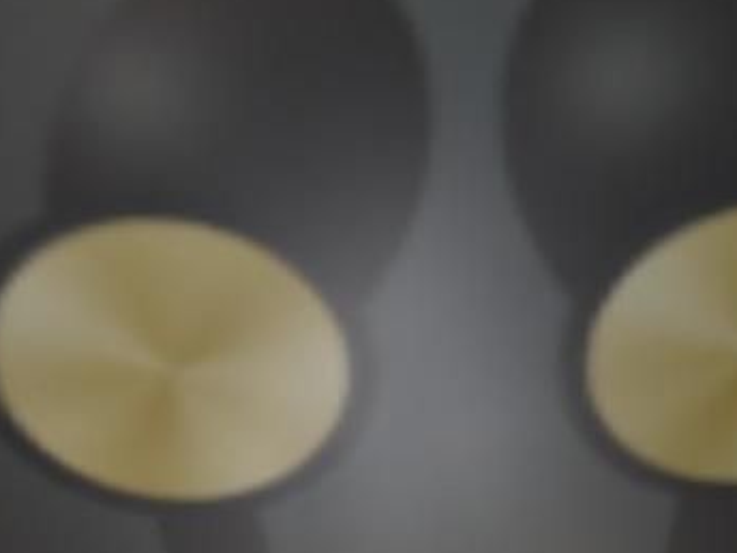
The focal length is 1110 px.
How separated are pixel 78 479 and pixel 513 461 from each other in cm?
2.7

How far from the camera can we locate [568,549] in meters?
0.072

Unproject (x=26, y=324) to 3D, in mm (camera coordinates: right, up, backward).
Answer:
(-19, -3, -63)

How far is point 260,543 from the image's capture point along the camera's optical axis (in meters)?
0.072

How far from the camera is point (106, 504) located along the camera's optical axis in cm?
7.1

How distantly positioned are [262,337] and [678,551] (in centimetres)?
3.1

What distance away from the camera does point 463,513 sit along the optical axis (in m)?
0.070

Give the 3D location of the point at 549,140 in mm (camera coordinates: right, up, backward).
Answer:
(9, 7, -56)

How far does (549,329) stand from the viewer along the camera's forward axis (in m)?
0.062

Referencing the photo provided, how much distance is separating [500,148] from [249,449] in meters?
0.025

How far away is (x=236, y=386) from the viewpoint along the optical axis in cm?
6.5

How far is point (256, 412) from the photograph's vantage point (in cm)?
6.6

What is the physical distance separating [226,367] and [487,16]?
2.6cm

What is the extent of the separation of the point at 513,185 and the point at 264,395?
0.065ft

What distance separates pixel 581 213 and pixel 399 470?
0.021 meters

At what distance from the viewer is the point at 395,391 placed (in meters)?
0.065

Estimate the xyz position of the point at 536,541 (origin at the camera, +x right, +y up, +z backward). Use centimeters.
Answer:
(1.1, -1.7, -7.2)

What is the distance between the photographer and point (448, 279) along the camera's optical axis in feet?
0.199
